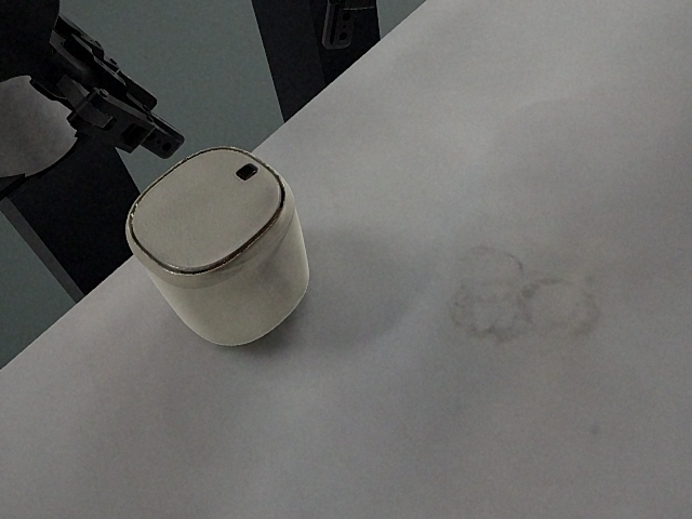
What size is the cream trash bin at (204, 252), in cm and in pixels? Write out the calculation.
Real size ≈ 17.0 cm
Opposite edges: (173, 166), (283, 321)
Apparent size = √((283 − 173)² + (321 − 166)²) = 190 px
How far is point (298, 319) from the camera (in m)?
0.688
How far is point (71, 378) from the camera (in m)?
0.682
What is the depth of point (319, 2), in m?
1.067
